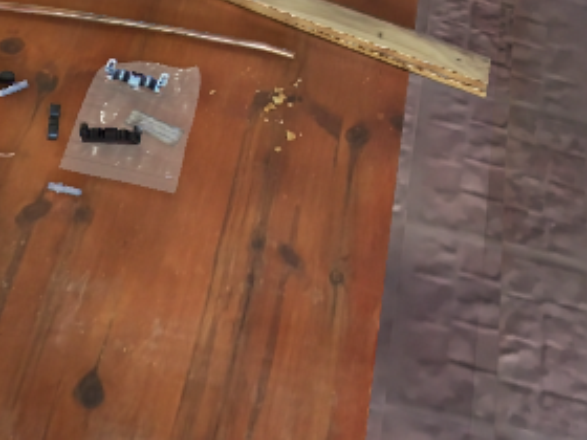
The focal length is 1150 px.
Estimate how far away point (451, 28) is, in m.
2.663
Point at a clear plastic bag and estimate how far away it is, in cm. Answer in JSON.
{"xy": [133, 105], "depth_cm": 134.1}
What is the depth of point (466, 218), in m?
2.305
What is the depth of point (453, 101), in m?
2.511
